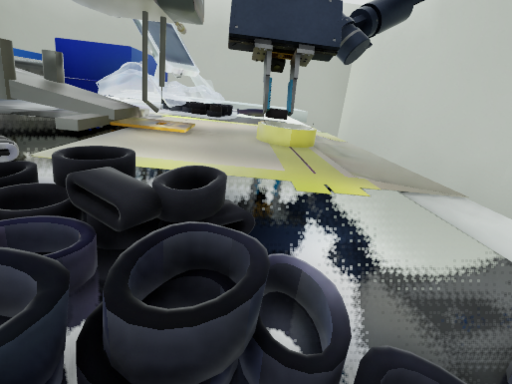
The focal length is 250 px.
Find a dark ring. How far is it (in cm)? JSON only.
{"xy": [176, 362], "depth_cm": 4.0}
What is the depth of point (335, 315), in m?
0.060
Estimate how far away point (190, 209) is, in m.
0.093
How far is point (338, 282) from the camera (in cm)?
9.1
